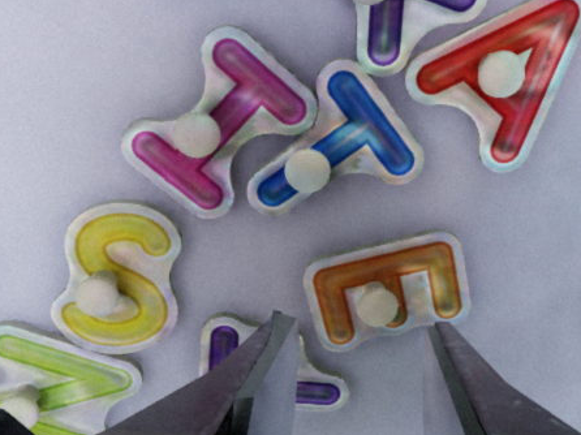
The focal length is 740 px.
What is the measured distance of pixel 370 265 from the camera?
0.20 m

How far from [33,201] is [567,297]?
0.15 m

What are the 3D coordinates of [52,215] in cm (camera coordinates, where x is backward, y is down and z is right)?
(-19.7, 0.0, -6.2)

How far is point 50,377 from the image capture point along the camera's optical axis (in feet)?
0.70

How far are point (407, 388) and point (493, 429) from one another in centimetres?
13.9

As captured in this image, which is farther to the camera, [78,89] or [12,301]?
[12,301]

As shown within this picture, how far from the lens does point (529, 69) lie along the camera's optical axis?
7.07 inches

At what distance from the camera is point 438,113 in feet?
0.62

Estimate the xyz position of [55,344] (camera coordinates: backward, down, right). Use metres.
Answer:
(-0.209, 0.035, -0.065)

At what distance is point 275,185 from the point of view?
19.1 centimetres

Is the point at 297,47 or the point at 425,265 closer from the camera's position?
the point at 297,47

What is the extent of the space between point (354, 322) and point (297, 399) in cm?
3.1

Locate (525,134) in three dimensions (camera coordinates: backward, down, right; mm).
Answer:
(-186, -21, 60)

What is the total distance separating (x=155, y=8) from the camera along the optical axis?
17.7 cm

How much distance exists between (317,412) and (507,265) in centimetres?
7.3

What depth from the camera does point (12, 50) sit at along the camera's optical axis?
0.591 ft

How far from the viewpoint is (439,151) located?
192mm

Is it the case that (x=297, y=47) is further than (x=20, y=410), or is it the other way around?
(x=20, y=410)

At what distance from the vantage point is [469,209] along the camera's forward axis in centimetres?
19.8

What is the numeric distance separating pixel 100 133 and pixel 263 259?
54 mm
